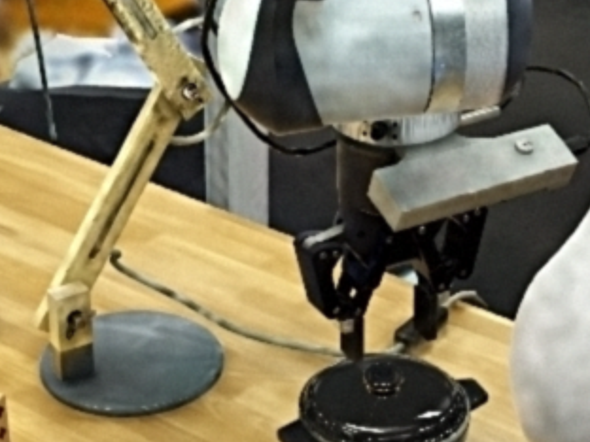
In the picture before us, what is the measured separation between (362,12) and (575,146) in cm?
22.5

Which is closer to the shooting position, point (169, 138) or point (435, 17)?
point (435, 17)

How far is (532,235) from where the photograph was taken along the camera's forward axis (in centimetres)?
315.0

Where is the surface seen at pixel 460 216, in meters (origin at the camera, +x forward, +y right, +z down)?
(1.238, 0.114, -0.003)

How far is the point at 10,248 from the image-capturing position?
1635 millimetres

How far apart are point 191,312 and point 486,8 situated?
58.3 cm

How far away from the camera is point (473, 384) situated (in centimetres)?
133.8

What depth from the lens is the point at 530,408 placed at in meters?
0.63

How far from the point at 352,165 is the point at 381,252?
0.227 feet

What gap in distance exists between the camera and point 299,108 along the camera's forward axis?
1.02 metres

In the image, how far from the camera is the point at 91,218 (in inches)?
55.09

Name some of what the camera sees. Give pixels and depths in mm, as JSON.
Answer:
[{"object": "grey cord", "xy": [161, 289], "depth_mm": 1458}, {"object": "pot lid", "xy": [384, 403], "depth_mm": 1282}]

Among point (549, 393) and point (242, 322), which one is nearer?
point (549, 393)

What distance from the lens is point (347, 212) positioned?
1202 mm

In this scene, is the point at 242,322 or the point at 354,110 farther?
the point at 242,322

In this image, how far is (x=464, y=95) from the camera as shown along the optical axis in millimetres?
1042

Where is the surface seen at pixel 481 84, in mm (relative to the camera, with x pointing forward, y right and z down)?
(1037, 107, -79)

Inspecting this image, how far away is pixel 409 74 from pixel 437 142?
0.14 m
